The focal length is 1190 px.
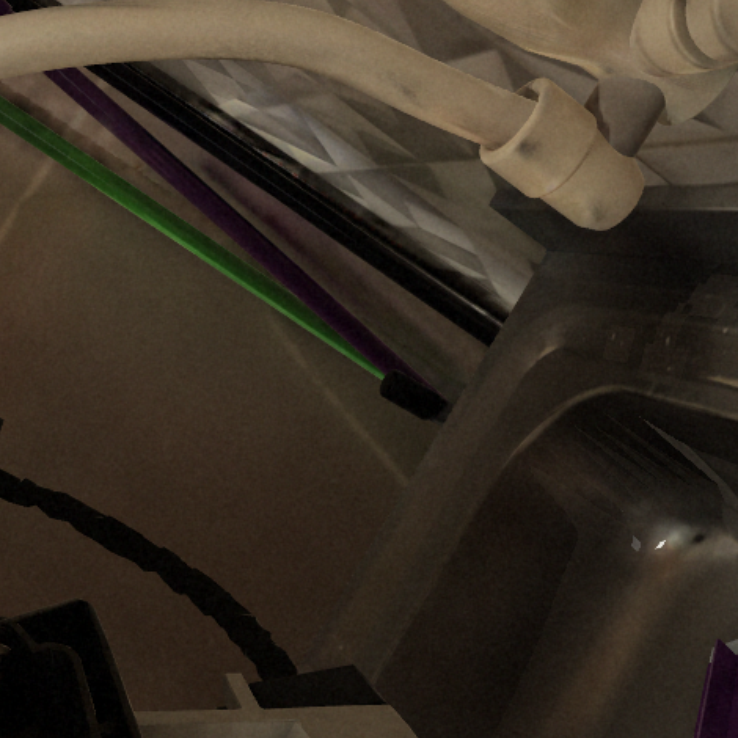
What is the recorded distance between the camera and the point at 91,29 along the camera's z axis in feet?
1.04

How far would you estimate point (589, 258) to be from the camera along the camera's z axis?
29.74 inches

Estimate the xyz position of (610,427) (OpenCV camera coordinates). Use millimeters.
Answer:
(142, 34, 708)

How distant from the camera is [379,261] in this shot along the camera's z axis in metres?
1.02

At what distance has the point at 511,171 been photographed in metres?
0.34

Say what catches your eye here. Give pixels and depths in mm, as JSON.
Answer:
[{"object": "purple broom handle", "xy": [295, 283], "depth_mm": 1033}, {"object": "steel sink bowl", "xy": [463, 674], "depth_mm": 733}, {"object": "black-capped pole", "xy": [409, 391], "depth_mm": 924}, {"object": "green broom handle", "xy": [156, 214], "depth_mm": 1066}, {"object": "black mop handle", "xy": [445, 300], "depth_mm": 1031}]

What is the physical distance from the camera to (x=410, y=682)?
0.72 meters

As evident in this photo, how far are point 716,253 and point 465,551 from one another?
0.23 meters

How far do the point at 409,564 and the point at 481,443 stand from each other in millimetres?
88

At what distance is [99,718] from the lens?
208 mm

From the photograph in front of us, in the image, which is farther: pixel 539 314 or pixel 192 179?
pixel 192 179

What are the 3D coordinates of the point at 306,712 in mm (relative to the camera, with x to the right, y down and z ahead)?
(-14, 75, 267)

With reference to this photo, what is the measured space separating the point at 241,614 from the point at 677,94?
0.20m

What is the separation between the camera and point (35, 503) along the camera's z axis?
370 millimetres

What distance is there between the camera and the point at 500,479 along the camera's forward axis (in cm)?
72.6

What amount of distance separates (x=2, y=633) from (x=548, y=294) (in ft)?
1.98

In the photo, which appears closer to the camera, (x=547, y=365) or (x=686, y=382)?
(x=686, y=382)

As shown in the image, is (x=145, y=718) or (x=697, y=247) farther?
(x=697, y=247)
